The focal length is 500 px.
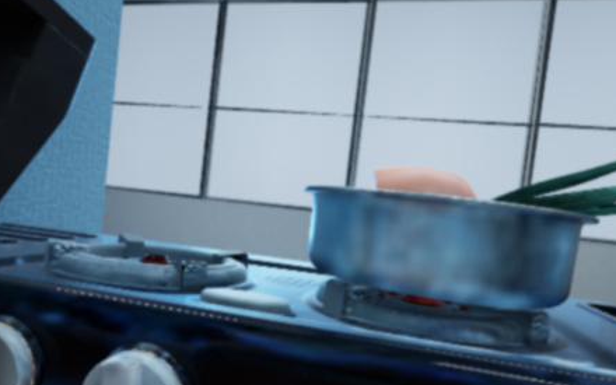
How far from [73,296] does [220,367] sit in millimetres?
51

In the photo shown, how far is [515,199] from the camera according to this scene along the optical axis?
0.175m

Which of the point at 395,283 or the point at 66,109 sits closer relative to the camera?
the point at 66,109

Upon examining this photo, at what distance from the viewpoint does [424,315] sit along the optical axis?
151mm

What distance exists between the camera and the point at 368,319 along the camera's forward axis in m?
0.156

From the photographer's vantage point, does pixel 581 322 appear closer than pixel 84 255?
No

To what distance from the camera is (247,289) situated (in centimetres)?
19.3

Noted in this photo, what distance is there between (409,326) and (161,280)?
0.277ft

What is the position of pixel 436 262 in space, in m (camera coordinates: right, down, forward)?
(0.036, 0.020, 0.143)

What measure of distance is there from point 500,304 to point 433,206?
3.4cm

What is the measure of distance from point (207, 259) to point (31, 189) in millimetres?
217

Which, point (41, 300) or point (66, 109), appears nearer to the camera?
point (66, 109)

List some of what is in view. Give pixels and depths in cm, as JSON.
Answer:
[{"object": "silver pan", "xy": [465, 238], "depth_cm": 14.2}]

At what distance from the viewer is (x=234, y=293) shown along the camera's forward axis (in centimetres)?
16.0

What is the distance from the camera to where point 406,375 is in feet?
0.406

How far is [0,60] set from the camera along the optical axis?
10.5 cm

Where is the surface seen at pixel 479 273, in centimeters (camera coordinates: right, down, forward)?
(4.7, 2.3, 14.2)

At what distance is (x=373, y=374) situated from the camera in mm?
125
